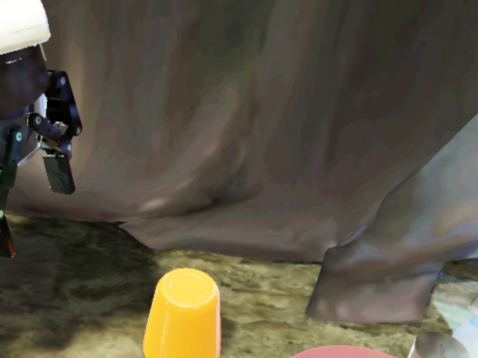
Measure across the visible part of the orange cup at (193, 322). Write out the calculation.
Physical size: about 6.6 cm
Endpoints: (150, 312), (219, 328)
Size in pixels = sqrt((219 - 150)^2 + (328 - 312)^2) = 71 px
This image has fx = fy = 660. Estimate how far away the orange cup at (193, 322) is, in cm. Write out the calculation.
Distance = focal length * physical size / size in pixels = 660 * 6.6 / 71 = 61.4 cm
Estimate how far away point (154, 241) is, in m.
0.759
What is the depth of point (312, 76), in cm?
71.7
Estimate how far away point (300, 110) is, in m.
0.740
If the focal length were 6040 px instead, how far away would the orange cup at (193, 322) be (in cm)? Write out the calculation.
Distance = focal length * physical size / size in pixels = 6040 * 6.6 / 71 = 561.5 cm
